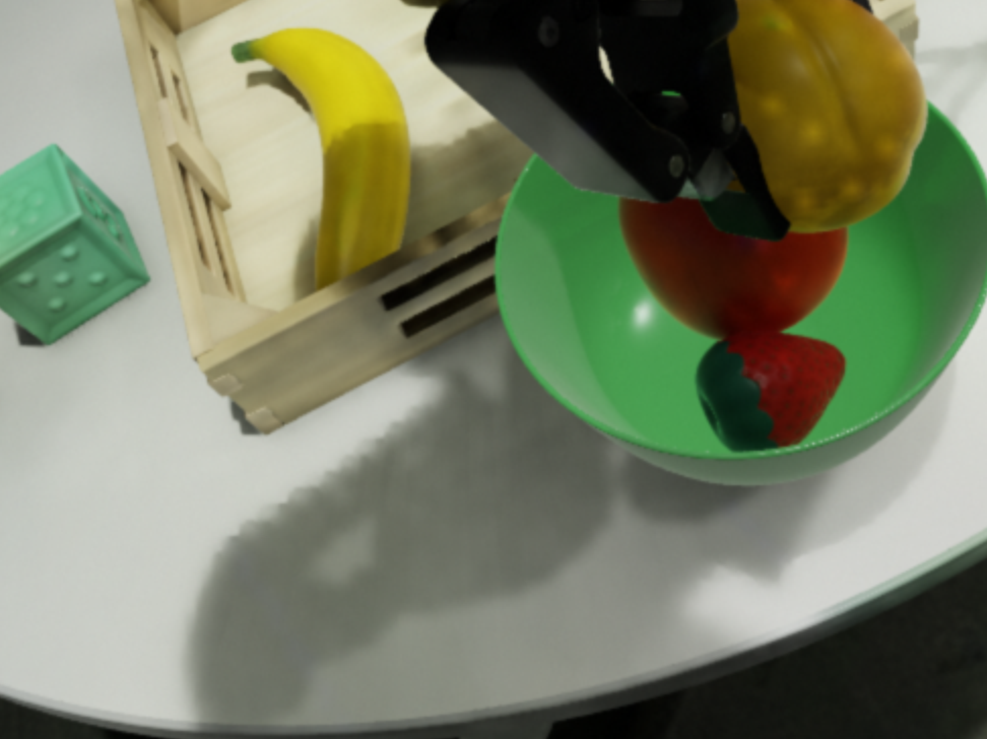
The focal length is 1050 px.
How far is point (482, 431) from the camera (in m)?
0.398
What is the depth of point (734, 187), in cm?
25.8
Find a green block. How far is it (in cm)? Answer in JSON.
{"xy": [61, 275], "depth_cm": 46.1}
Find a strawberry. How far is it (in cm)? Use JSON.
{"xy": [776, 400], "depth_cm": 32.6}
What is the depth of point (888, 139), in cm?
24.7
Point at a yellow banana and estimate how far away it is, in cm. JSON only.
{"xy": [368, 102], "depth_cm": 46.8}
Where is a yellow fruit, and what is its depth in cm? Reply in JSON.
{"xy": [841, 161], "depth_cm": 24.5}
